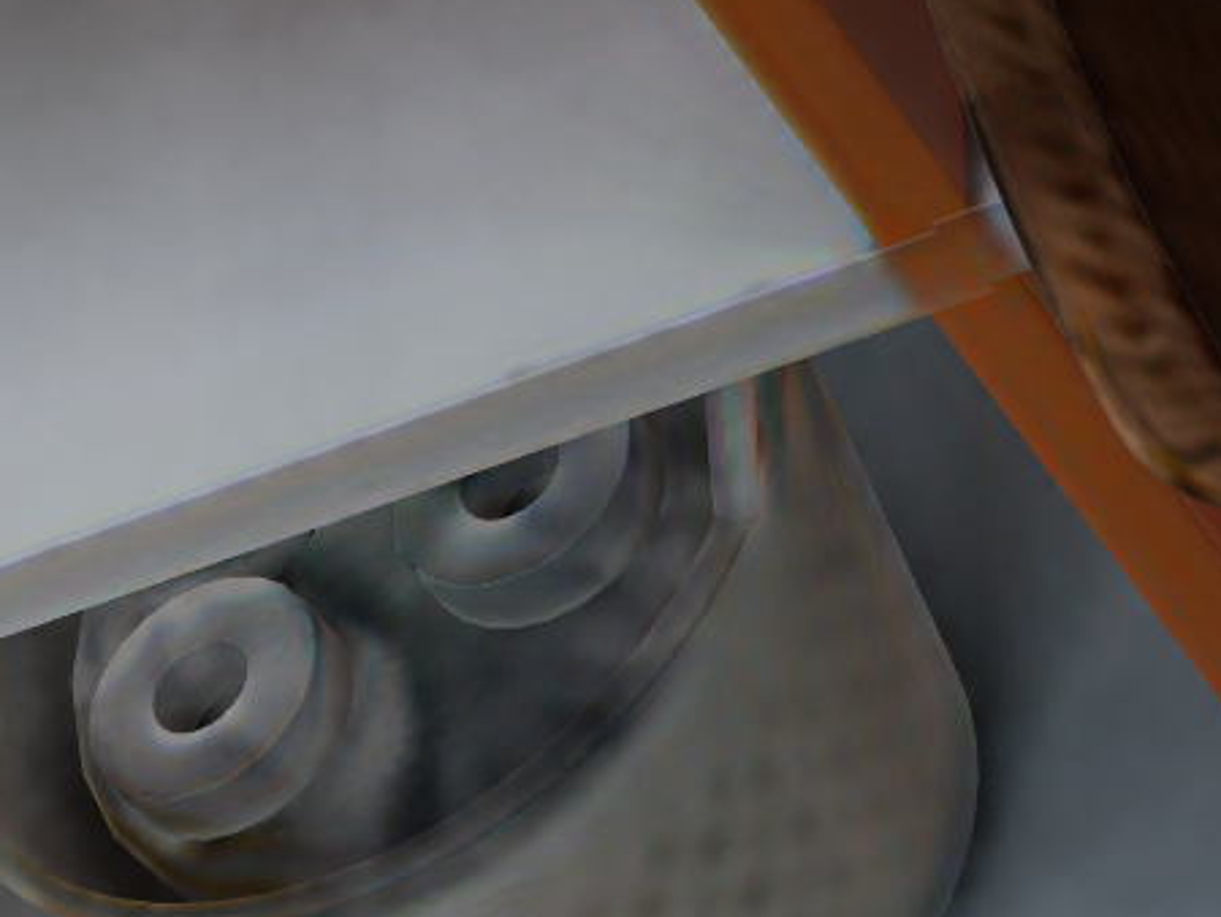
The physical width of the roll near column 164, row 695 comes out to 5 cm.
